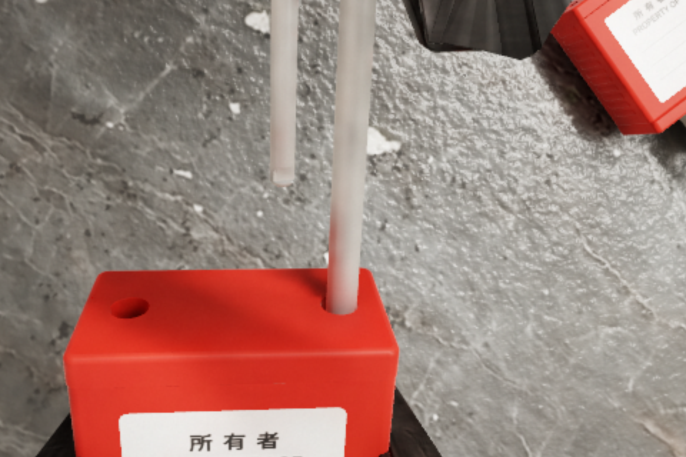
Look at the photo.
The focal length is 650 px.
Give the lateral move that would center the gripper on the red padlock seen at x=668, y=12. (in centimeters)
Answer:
Approximately 12 cm right.
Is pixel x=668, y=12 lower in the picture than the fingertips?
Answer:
No.
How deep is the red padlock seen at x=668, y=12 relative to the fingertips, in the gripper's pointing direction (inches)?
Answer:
Approx. 4 in.
